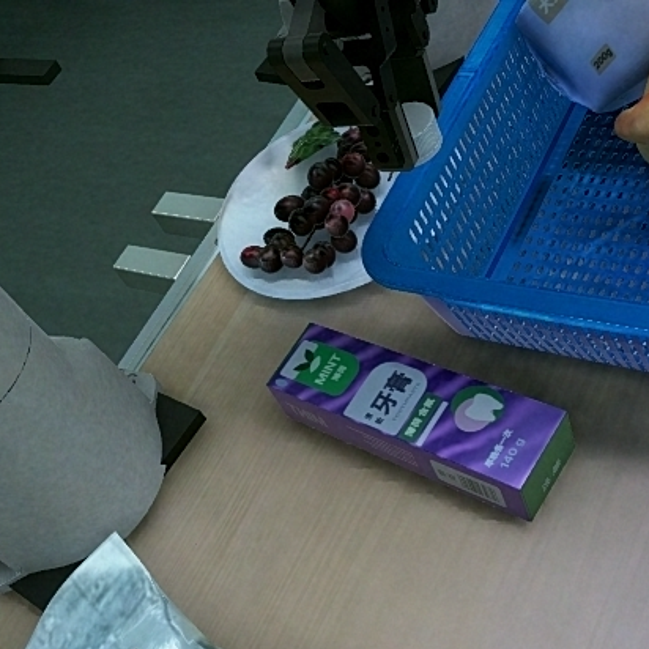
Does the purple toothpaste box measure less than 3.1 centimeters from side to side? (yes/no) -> no
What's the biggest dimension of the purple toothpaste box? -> I'd put the purple toothpaste box at 19.1 centimeters.
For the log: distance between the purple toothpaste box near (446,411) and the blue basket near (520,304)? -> I get 8.6 centimeters.
